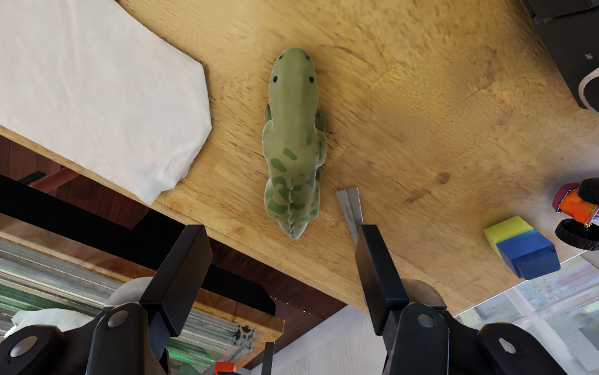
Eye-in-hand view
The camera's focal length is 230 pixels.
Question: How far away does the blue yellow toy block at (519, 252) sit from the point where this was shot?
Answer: 20.0 cm.

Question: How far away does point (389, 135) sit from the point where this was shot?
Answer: 18.6 cm.

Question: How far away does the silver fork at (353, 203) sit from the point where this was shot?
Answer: 22.0 cm.

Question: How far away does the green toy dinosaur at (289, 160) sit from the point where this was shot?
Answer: 14.0 cm.

